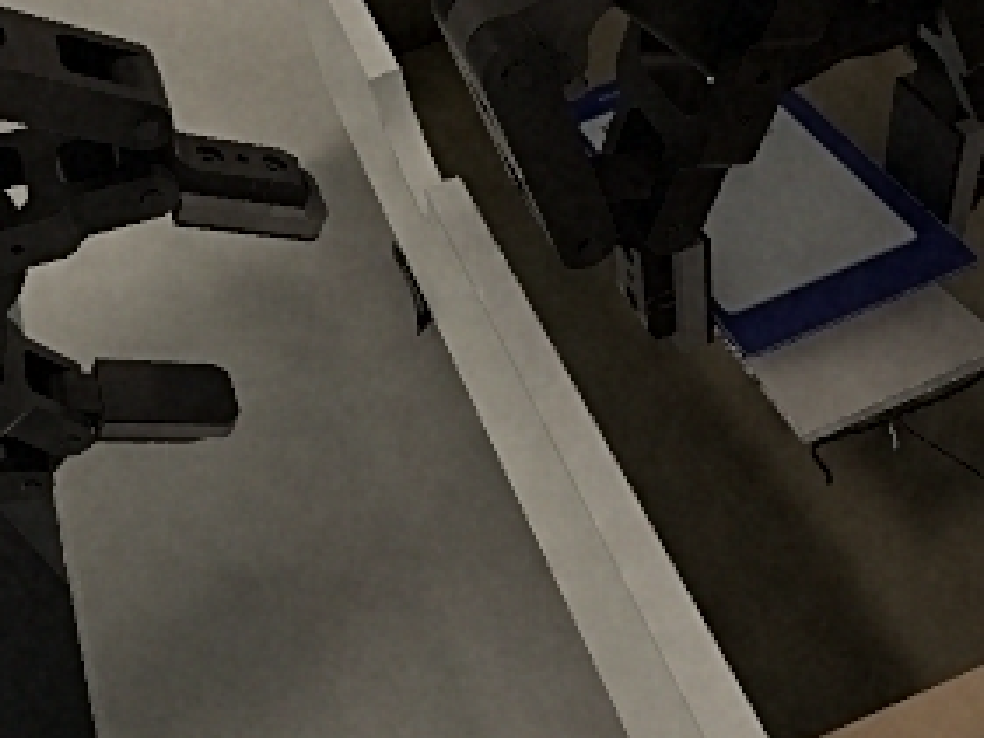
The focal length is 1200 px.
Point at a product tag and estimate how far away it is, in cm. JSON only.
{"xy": [831, 264], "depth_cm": 26.3}
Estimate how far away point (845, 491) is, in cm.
28.2
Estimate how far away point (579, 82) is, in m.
0.199
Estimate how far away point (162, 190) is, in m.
0.264
